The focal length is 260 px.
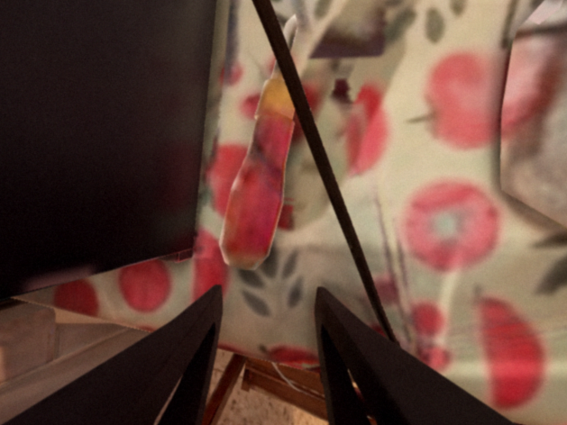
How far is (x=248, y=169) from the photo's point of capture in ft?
0.343

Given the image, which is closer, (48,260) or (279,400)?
(48,260)

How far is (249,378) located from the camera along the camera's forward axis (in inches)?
19.82

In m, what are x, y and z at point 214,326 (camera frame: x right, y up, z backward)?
(-0.026, -0.042, -0.096)

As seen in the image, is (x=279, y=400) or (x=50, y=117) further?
(x=279, y=400)

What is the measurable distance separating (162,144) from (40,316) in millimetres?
905

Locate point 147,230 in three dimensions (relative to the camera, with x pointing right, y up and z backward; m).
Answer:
(-0.052, -0.007, -0.099)

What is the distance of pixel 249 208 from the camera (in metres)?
0.102

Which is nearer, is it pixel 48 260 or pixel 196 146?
pixel 48 260

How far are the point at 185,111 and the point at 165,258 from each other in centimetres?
6.8

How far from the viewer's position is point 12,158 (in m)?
0.057

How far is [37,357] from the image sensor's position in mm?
695

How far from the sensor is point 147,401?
0.155ft

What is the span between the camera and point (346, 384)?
87 mm

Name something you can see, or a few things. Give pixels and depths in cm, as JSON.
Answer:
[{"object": "thin black cable", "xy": [297, 94], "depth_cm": 5.4}]

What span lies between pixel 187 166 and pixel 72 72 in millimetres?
55

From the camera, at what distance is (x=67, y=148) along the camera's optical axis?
67 millimetres

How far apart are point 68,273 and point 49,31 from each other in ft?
0.199
